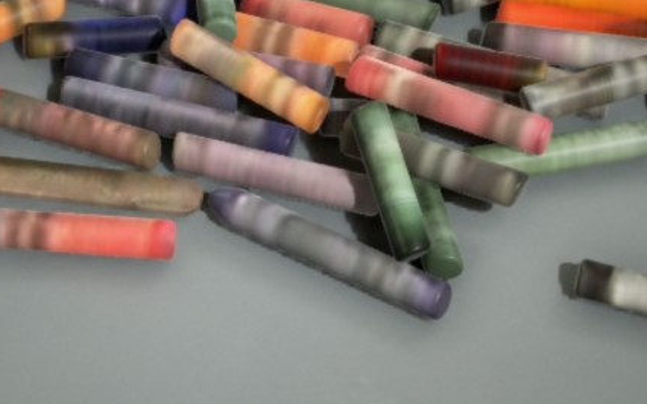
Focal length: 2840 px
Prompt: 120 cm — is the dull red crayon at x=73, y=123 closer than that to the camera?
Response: Yes.

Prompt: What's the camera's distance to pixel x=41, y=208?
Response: 59.6 cm.

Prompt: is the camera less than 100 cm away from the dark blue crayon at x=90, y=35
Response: Yes.

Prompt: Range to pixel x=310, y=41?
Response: 61.7 cm.

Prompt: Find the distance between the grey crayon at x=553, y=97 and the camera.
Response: 59.8 cm.

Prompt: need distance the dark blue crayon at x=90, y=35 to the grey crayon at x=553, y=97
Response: 10.2 cm.

